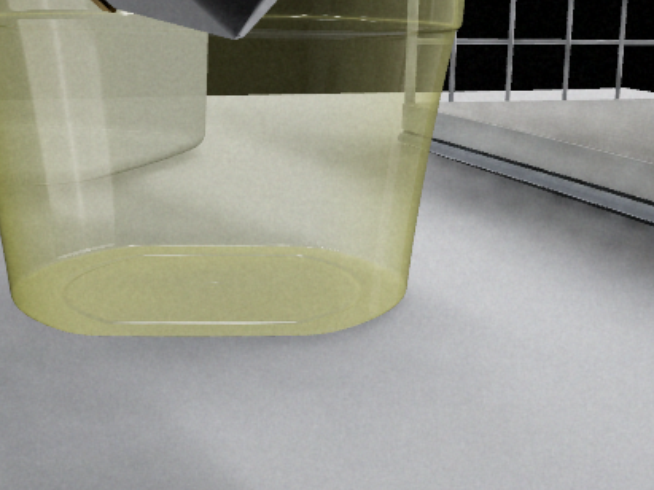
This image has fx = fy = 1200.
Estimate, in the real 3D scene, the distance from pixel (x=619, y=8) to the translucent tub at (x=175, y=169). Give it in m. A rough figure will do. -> ~1.38 m
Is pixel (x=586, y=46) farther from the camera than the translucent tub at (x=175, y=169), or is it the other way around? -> My answer is pixel (x=586, y=46).
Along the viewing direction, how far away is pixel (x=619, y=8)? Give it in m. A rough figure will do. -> I'd say 1.48 m.
